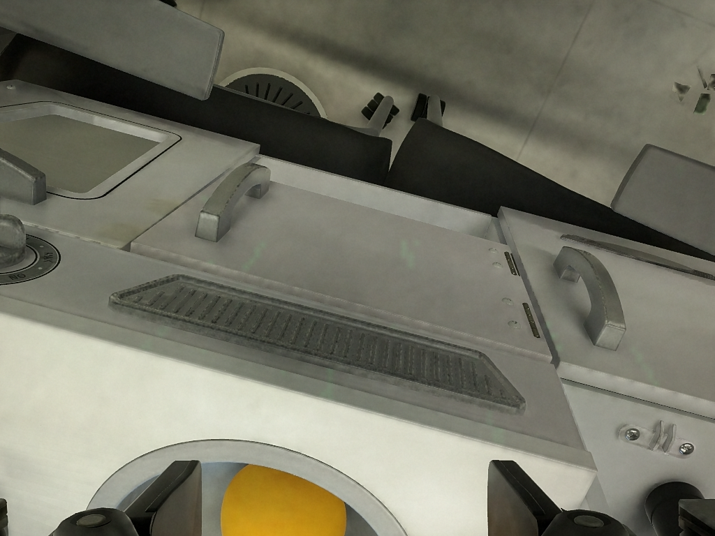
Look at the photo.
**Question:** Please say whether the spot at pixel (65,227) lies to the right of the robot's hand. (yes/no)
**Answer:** No

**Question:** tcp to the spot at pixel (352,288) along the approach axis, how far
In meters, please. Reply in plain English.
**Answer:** The remaining forward travel before the fingers are even with the spot at pixel (352,288) is 0.186 meters.

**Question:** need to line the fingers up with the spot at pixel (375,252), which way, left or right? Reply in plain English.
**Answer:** Relative to the end effector, the spot at pixel (375,252) falls on the right.

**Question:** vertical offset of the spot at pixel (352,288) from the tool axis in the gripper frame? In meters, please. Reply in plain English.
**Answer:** The gripper's vertical error to the spot at pixel (352,288), expressed in its own frame, is 0.047 meters up.

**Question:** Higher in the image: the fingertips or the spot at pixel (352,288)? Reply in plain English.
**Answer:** The spot at pixel (352,288) is higher in the image.

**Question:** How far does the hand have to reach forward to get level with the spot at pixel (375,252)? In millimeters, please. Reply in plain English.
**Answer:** Ignoring sideways offset, the spot at pixel (375,252) is ahead of the fingertips along the gripper's axis by 247 millimeters.

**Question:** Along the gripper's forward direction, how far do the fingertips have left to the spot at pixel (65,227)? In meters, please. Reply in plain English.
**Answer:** The remaining forward travel before the fingers are even with the spot at pixel (65,227) is 0.173 meters.

